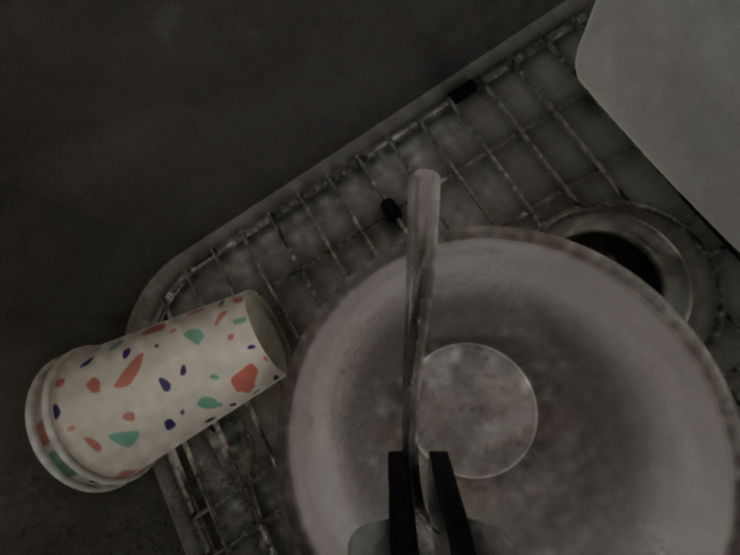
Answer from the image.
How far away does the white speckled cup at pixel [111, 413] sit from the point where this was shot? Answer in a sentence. Seen from the camera, the white speckled cup at pixel [111, 413] lies at a depth of 0.18 m.
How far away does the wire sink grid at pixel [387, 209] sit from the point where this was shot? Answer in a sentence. Seen from the camera, the wire sink grid at pixel [387, 209] lies at a depth of 0.26 m.
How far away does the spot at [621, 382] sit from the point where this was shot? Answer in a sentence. Seen from the camera, the spot at [621, 382] lies at a depth of 0.19 m.
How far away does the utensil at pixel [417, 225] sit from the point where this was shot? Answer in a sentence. Seen from the camera, the utensil at pixel [417, 225] lies at a depth of 0.12 m.
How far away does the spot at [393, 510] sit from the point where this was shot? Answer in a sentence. Seen from the camera, the spot at [393, 510] lies at a depth of 0.10 m.
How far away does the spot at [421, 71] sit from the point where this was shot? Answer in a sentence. Seen from the camera, the spot at [421, 71] lies at a depth of 0.25 m.
